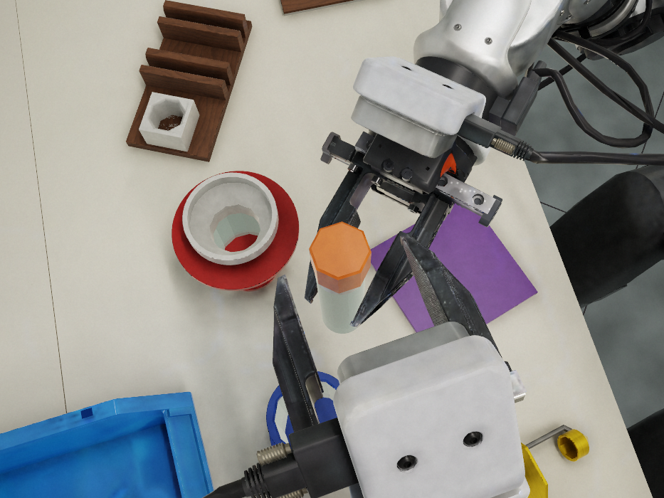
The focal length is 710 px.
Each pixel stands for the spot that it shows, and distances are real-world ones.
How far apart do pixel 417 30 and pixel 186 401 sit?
1.248 feet

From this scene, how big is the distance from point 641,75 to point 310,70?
1100 mm

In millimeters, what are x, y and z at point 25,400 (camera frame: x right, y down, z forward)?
(-231, 114, 540)

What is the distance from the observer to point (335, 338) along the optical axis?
549 mm

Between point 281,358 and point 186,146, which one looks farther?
point 186,146

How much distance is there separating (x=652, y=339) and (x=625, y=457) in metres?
0.865

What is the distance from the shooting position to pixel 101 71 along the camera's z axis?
0.637 meters

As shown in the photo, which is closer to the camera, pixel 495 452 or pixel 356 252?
pixel 495 452

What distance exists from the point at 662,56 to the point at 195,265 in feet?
4.407

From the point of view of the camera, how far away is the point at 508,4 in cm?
35.6

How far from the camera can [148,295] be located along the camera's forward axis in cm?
56.5

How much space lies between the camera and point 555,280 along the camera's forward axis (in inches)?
22.03

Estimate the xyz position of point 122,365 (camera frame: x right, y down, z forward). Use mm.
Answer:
(-160, 89, 547)

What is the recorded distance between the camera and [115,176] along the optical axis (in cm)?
60.2

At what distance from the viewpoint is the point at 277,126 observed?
613mm

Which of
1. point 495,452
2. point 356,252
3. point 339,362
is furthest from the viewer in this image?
point 339,362

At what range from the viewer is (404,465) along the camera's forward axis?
0.199 metres
